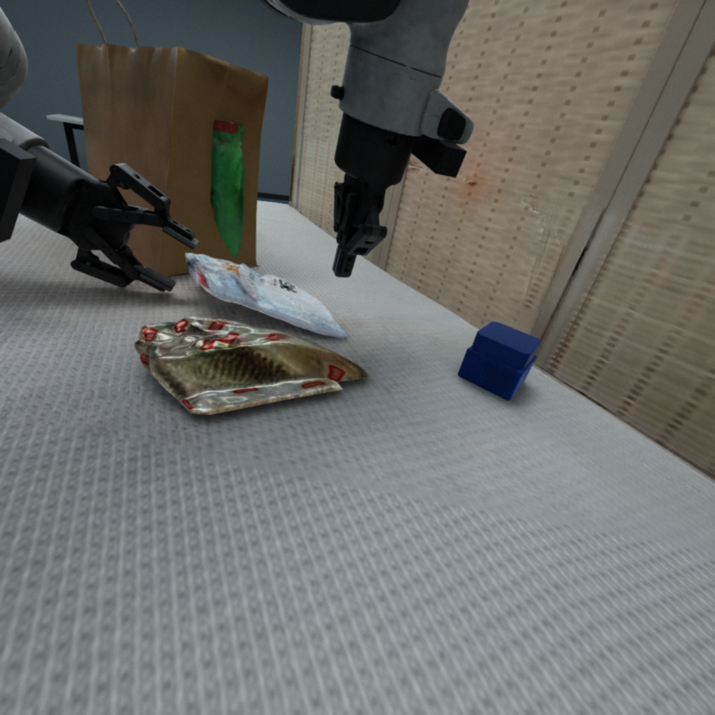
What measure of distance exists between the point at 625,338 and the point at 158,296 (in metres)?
0.667

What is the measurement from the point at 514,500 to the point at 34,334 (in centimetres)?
45.9

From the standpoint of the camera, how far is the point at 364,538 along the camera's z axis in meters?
0.221

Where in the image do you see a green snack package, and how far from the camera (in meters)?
[228, 178], 0.532 meters

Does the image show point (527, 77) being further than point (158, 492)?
Yes

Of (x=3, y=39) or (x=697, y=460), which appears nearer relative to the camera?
(x=3, y=39)

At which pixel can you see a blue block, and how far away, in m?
(509, 359), 0.372 m

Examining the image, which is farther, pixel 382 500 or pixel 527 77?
pixel 527 77

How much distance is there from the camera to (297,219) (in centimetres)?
104.8

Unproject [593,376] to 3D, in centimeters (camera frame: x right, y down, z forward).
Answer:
(38.4, 3.0, 57.5)

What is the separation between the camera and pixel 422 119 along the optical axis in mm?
319

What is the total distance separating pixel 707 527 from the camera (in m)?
0.278

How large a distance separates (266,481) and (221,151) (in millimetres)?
487

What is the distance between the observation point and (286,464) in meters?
0.260

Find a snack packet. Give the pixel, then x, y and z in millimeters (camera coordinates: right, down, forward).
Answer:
(241, 291), at (-137, -78, 419)

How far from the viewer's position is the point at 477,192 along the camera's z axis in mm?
685

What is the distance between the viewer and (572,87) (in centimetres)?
53.2

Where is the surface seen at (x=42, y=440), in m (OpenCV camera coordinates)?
(-0.215, 0.057, 0.242)

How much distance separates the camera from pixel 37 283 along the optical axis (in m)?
0.432

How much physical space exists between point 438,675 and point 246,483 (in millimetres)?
150
